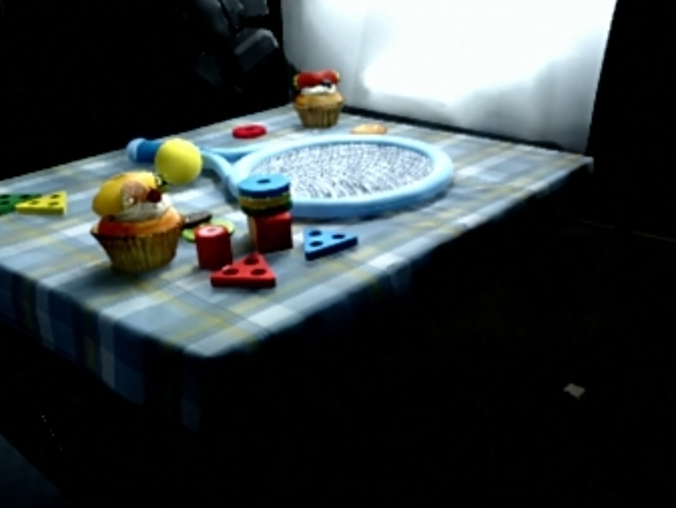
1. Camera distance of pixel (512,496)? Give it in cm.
141.5 cm or so.
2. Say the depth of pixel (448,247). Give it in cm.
64.8 cm or so.
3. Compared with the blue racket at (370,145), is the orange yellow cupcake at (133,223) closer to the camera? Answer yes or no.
Yes.
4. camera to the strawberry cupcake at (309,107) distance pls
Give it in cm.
The strawberry cupcake at (309,107) sits about 98.4 cm away.
